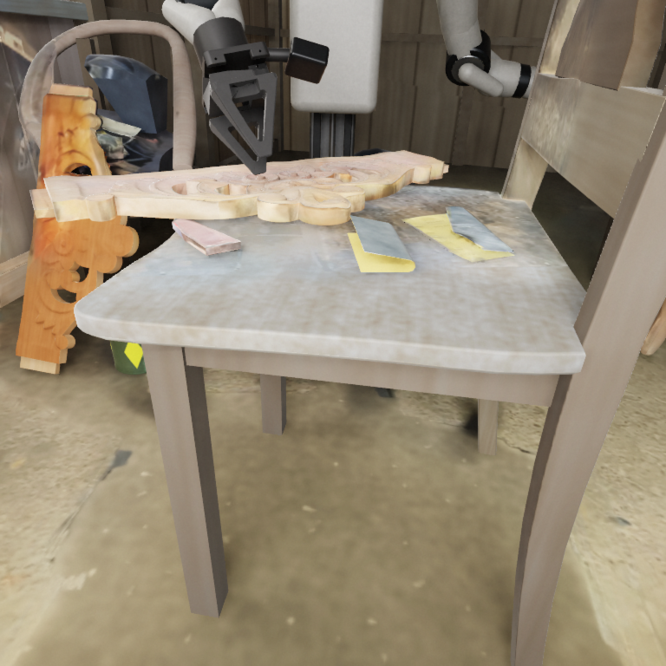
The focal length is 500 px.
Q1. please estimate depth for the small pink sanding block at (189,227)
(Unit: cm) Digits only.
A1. 52.8

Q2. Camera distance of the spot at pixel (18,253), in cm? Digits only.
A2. 147.6

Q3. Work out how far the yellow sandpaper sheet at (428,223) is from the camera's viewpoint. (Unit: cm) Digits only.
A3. 59.5

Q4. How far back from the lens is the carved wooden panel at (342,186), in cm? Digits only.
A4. 64.4

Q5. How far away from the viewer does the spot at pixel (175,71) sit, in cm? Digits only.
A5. 126.1

